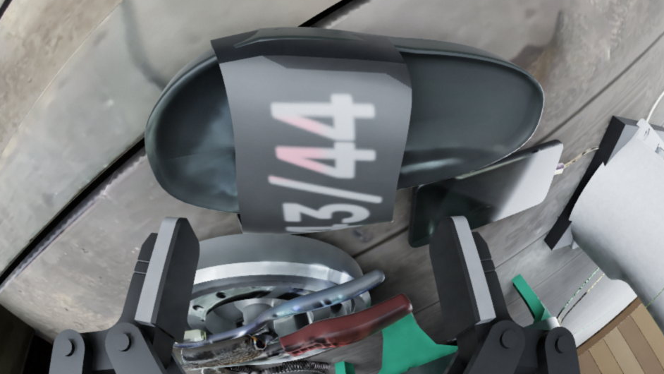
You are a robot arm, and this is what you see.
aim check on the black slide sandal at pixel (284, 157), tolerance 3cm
yep
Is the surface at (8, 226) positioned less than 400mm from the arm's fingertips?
yep
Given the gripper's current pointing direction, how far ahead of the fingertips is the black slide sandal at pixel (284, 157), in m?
0.022m or so.
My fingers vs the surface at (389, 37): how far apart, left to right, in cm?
3.7cm to the right, approximately.
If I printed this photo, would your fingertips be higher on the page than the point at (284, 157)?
Nope.
